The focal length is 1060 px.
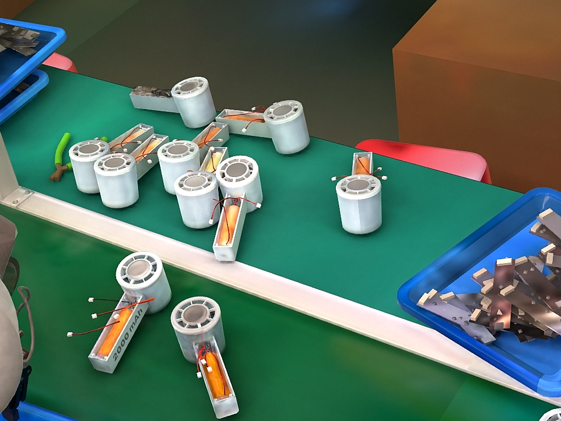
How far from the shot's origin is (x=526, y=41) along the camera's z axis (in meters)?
2.123

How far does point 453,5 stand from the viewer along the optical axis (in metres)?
2.273

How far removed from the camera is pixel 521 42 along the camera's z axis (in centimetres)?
212.2

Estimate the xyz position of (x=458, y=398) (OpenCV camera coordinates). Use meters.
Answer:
(0.195, 0.205, 1.159)

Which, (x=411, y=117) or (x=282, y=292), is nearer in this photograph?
(x=282, y=292)

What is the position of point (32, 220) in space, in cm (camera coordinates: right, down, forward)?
(-35.3, 1.4, 151.1)

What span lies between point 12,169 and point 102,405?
0.467 m

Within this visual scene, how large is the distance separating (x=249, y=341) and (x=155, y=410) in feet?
0.464

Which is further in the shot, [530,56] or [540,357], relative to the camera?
[530,56]

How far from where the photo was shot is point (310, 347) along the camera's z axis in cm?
124.8

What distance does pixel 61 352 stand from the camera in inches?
51.06

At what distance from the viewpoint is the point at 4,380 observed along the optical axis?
1.946 feet

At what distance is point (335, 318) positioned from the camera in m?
1.272

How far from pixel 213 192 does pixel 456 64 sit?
0.864 m

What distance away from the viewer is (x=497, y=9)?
2.234m

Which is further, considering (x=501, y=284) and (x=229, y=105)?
(x=229, y=105)

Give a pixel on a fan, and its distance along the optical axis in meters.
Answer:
[189, 90], 1.594 meters

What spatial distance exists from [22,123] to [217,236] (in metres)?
0.502
